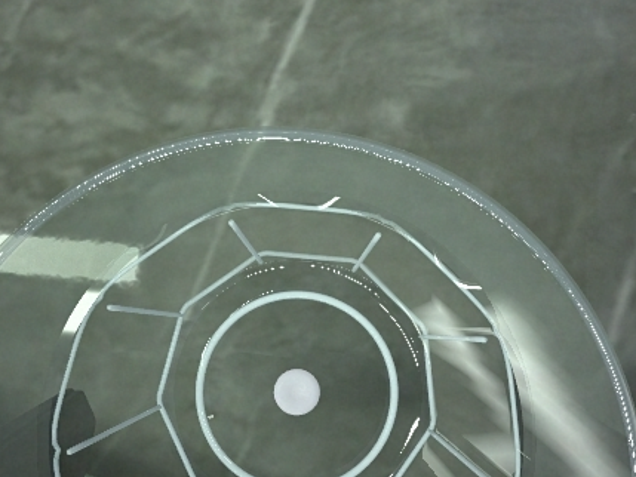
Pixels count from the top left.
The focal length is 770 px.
the point at (395, 3) camera distance (metres) = 0.224
distance camera to the point at (282, 105) (metres) = 0.223
the point at (169, 58) depth value (metres) = 0.224
estimated depth of the point at (461, 116) (metres) = 0.223
